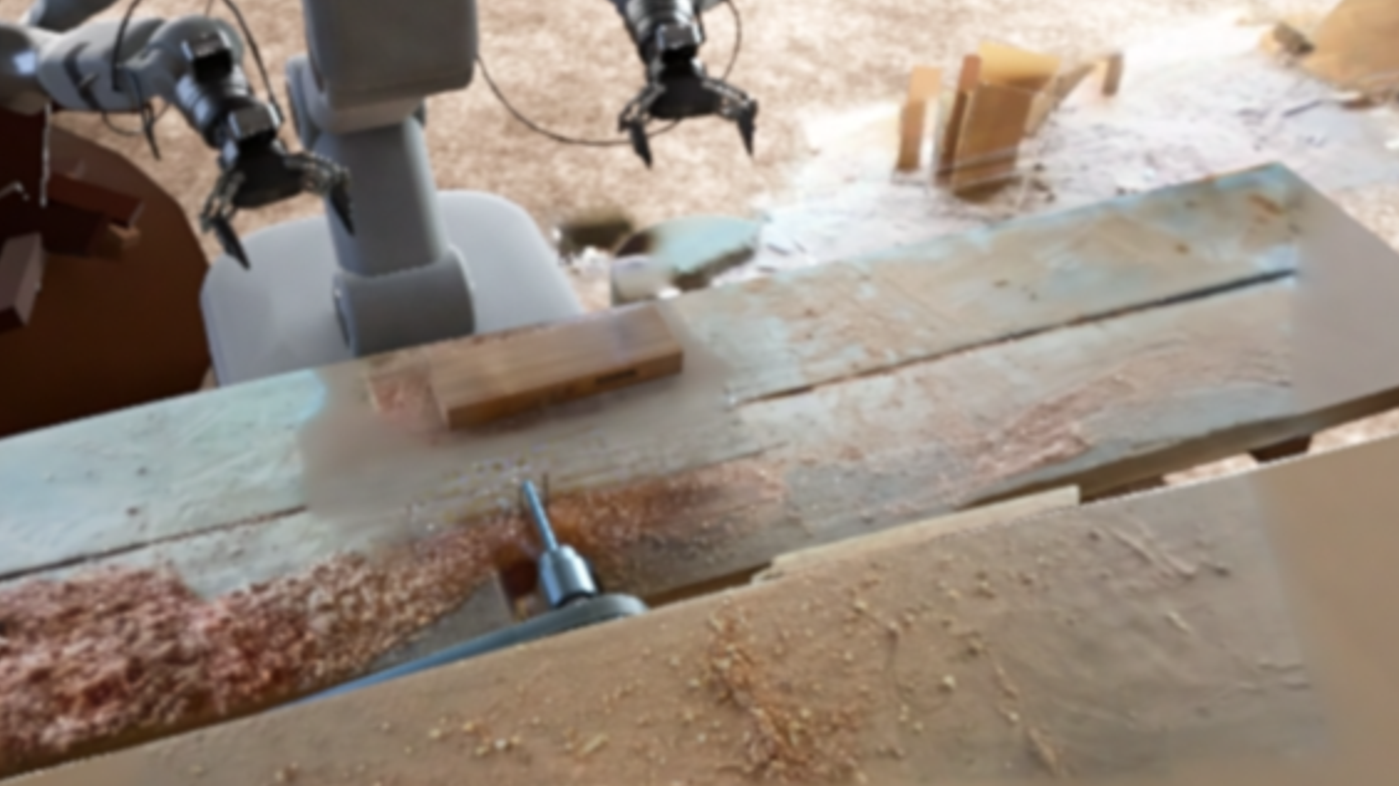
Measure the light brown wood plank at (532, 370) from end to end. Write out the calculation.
Physical span ≈ 24.5 cm
Edges: (434, 395), (674, 335)
Apparent span = sqrt((674 - 434)^2 + (395 - 335)^2) = 247 px
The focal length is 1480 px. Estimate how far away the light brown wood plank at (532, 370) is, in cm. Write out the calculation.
Distance = focal length * physical span / apparent span = 1480 * 24.5 / 247 = 146.8 cm
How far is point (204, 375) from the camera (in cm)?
260.1
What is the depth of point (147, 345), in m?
2.615
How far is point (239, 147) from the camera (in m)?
1.412
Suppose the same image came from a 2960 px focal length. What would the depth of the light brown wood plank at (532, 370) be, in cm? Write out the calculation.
Distance = focal length * physical span / apparent span = 2960 * 24.5 / 247 = 293.6 cm
